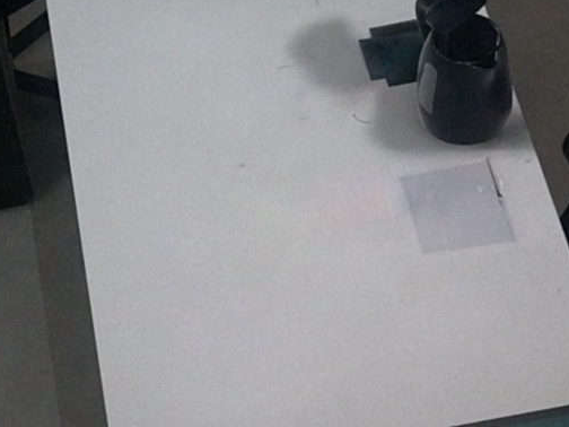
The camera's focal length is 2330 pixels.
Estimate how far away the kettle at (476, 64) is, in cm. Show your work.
Physical span ≈ 14.7 cm
Edge pixels: (418, 65), (508, 64)
Span in pixels = sqrt((508 - 418)^2 + (65 - 64)^2) = 90 px
Depth = focal length * physical span / span in pixels = 2330 * 14.7 / 90 = 380.6 cm
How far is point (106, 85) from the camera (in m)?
4.129
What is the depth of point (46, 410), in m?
4.572
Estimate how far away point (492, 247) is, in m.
3.744
